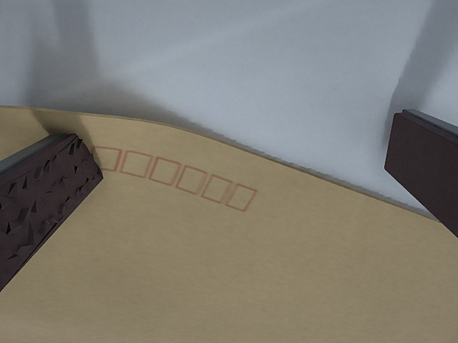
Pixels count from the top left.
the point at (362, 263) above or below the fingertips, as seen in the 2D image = below
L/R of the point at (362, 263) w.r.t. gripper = right
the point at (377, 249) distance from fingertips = 77 millimetres
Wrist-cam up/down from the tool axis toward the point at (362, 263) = down
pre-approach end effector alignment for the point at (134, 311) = 49 millimetres left and 86 millimetres down
